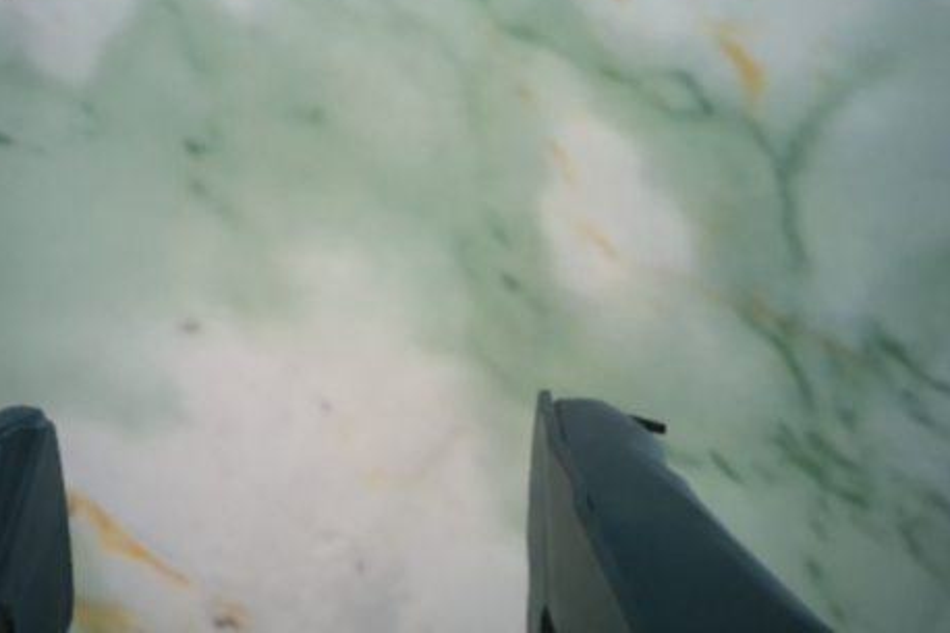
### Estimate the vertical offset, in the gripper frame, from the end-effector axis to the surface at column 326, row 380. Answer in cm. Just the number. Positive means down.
4.0

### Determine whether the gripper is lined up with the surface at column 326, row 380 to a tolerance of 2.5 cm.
No.

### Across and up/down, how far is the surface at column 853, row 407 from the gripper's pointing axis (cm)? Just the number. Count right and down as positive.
5.8, 4.3

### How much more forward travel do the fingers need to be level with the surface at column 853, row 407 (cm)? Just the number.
6.9

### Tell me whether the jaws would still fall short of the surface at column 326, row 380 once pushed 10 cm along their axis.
No.

